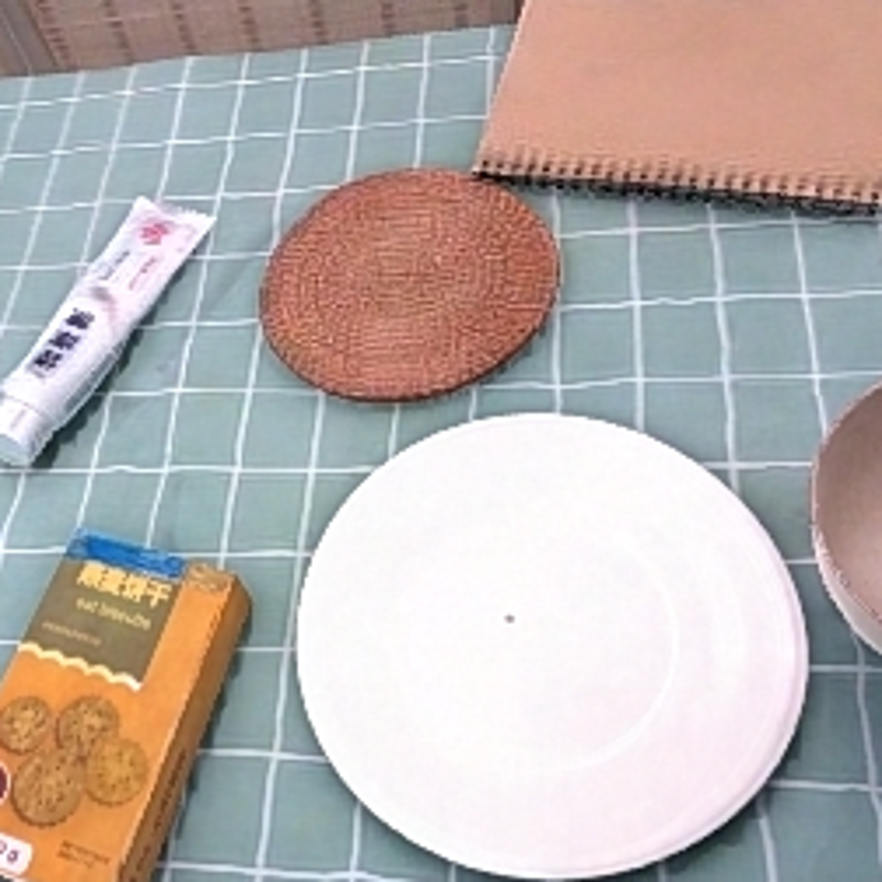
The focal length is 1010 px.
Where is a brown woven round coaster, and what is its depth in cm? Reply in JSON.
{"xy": [348, 271], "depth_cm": 54.1}
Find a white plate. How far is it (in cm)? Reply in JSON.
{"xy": [565, 663], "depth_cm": 42.0}
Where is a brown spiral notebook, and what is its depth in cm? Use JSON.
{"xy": [677, 54], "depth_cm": 55.8}
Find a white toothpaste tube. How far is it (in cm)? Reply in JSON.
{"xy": [141, 260], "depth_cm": 56.9}
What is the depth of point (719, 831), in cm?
38.0
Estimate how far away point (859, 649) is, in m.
0.400
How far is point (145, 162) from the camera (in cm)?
62.5
